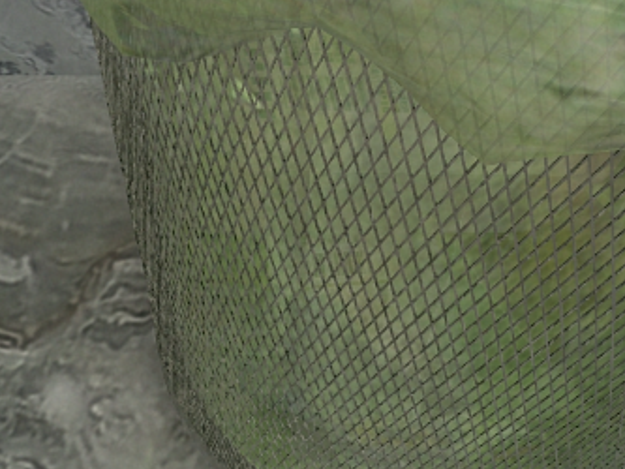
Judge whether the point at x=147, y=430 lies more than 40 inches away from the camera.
No.
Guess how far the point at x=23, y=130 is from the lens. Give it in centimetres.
48.6 centimetres from the camera.
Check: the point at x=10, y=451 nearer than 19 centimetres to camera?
No.
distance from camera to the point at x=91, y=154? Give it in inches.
Somewhere near 18.9 inches.
